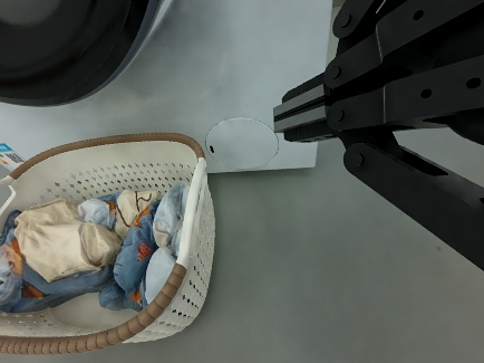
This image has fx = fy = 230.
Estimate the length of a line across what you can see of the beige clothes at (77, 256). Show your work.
Actual span ~ 14.0 cm
Endpoints: (61, 197), (87, 292)
Span in pixels = sqrt((87 - 61)**2 + (292 - 197)**2) = 98 px
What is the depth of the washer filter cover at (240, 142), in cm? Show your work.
Actual span ~ 10.6 cm
Endpoints: (206, 142), (278, 142)
Span in pixels = 278 - 206 = 72 px
Distance from the camera = focal length * actual span / span in pixels = 230 * 10.6 / 72 = 33.9 cm
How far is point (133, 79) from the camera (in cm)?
28.1
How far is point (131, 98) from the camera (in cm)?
30.3
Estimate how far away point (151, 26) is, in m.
0.172
